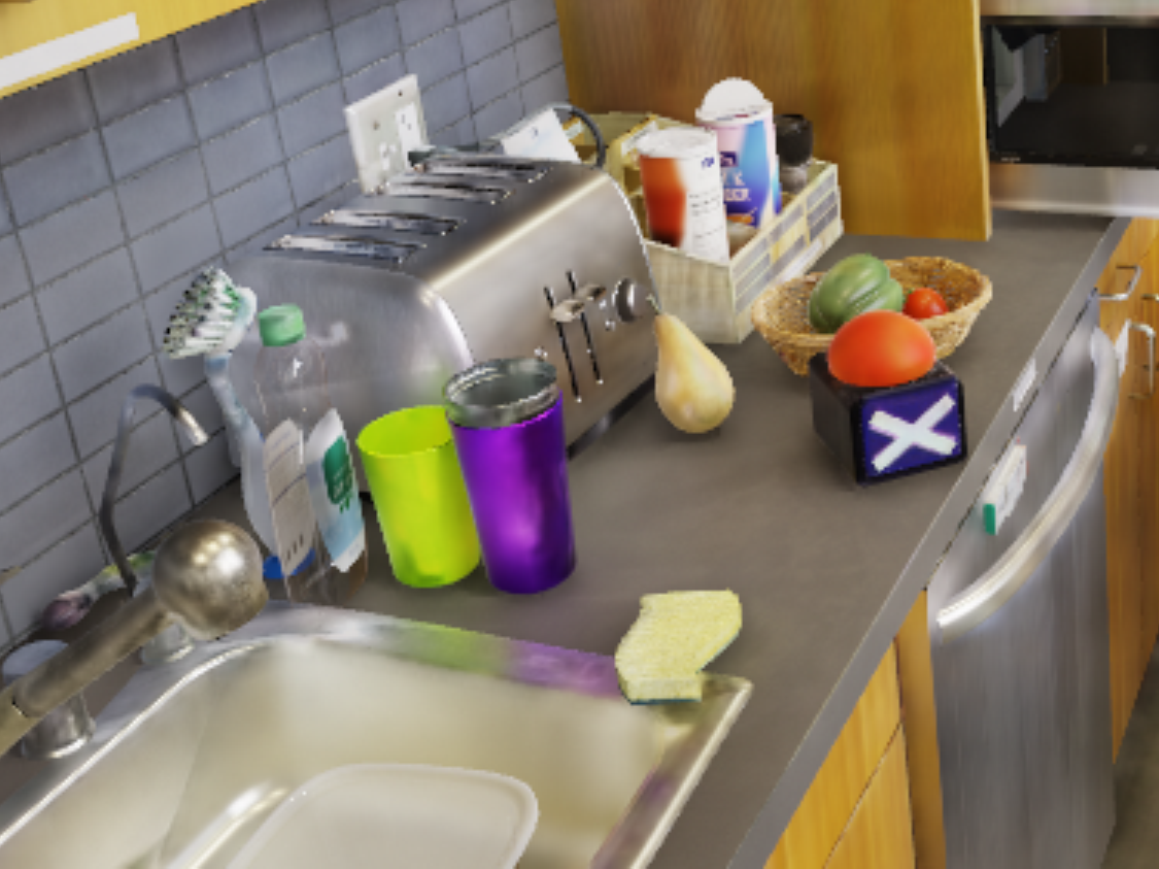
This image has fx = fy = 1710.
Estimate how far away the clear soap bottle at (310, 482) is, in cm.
126.6
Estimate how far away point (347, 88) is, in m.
1.575
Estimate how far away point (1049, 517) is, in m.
1.432
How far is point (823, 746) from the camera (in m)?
1.094
